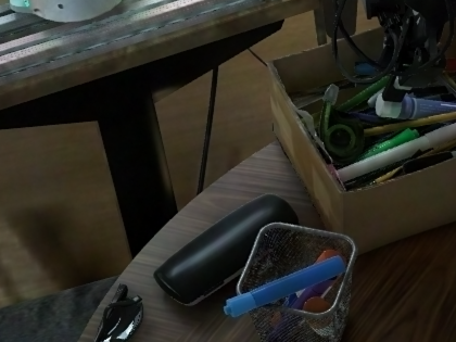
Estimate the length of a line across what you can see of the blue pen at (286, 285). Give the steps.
Actual size ≈ 9.2 cm
Edges: (254, 299), (343, 262)
Size in pixels = √((343 - 254)² + (299 - 262)²) = 96 px
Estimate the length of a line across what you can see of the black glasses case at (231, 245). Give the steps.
Actual size ≈ 15.9 cm
Edges: (166, 292), (289, 204)
Size in pixels = √((289 - 166)² + (292 - 204)²) = 151 px
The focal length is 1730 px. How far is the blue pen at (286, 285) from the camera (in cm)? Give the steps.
Depth = focal length · actual size / size in pixels = 1730 · 9.2 / 96 = 165.8 cm
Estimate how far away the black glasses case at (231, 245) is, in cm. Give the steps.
Depth = focal length · actual size / size in pixels = 1730 · 15.9 / 151 = 182.2 cm
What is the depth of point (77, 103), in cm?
233.8
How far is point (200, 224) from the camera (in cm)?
181.6
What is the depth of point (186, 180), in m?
3.144
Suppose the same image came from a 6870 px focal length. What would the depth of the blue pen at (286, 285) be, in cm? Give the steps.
Depth = focal length · actual size / size in pixels = 6870 · 9.2 / 96 = 658.4 cm
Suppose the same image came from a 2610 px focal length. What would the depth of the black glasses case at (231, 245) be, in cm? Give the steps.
Depth = focal length · actual size / size in pixels = 2610 · 15.9 / 151 = 274.8 cm
